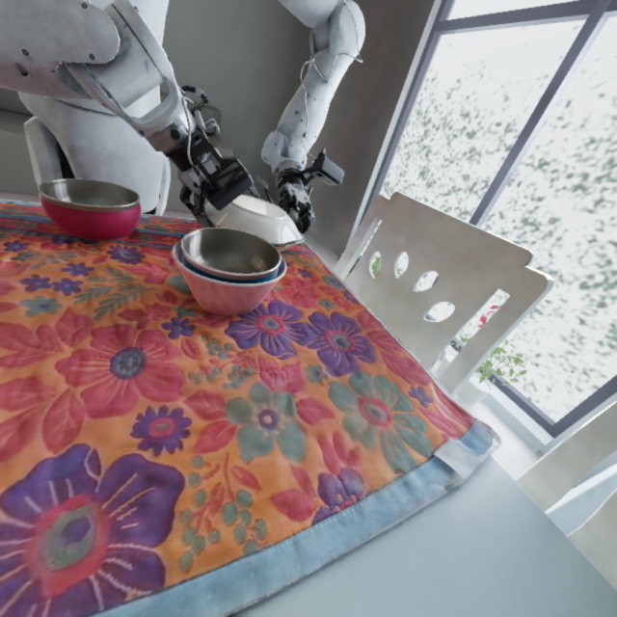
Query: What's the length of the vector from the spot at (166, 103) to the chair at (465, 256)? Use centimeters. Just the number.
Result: 51.2
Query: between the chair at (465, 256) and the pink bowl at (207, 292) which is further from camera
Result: chair
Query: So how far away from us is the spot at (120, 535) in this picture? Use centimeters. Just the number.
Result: 16.7
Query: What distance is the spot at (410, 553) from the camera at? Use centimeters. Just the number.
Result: 20.5
